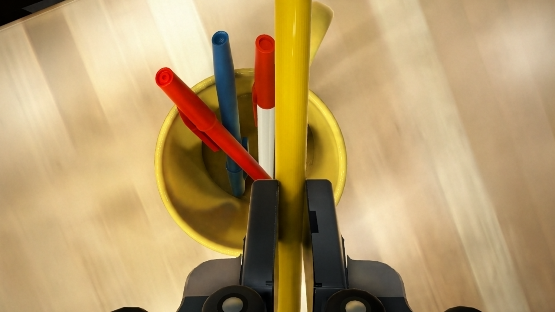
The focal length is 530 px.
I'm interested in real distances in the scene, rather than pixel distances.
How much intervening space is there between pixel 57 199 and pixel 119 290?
0.236 ft

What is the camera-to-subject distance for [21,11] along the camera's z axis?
578 mm

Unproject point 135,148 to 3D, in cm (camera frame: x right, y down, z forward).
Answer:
(-9.1, -0.5, 33.9)

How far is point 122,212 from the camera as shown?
34.2cm

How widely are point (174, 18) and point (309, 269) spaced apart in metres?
0.250

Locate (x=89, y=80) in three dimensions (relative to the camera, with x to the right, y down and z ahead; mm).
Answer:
(-119, -47, 335)

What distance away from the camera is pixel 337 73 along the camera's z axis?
336 millimetres

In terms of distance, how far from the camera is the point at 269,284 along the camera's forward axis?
0.352ft

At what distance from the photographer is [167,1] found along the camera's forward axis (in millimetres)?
332

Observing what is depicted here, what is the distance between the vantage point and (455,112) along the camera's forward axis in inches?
13.36

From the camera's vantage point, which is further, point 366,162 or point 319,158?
point 366,162

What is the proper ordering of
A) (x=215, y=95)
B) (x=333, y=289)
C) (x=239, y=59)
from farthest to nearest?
(x=239, y=59) > (x=215, y=95) > (x=333, y=289)

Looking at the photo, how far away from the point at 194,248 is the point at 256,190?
22.5cm

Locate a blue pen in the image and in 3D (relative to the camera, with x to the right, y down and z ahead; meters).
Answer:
(221,42), at (-0.022, -0.044, 0.208)

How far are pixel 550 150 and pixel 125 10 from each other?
0.284m

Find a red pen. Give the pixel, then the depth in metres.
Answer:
(234, 147), 0.259 metres

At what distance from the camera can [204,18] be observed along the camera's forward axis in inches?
13.10

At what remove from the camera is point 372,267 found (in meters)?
0.115

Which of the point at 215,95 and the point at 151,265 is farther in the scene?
the point at 151,265
